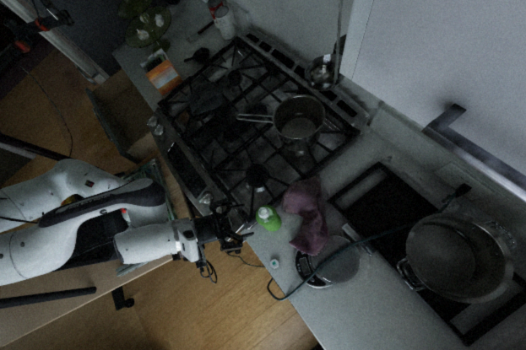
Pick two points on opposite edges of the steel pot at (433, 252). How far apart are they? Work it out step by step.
Physical span ~ 21.6 cm
Opposite edges: (447, 298), (465, 215)
Span in pixels = sqrt((465 - 447)**2 + (298 - 215)**2) = 85 px
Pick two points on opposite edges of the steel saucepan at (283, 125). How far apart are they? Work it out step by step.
Physical span ~ 16.3 cm
Opposite edges: (277, 105), (292, 150)
Span in pixels = sqrt((292 - 277)**2 + (150 - 105)**2) = 47 px
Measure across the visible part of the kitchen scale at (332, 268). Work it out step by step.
Physical span ~ 17.5 cm
Opposite edges: (311, 286), (360, 257)
Span in pixels = sqrt((360 - 311)**2 + (286 - 257)**2) = 57 px
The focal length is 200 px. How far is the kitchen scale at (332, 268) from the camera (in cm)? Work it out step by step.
Depth = focal length * physical span / span in pixels = 200 * 17.5 / 57 = 61.4 cm
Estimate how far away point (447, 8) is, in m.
0.149
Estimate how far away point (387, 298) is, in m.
0.605
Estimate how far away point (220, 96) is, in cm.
90.7
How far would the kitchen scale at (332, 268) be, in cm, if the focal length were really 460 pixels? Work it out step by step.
Depth = focal length * physical span / span in pixels = 460 * 17.5 / 57 = 141.2 cm
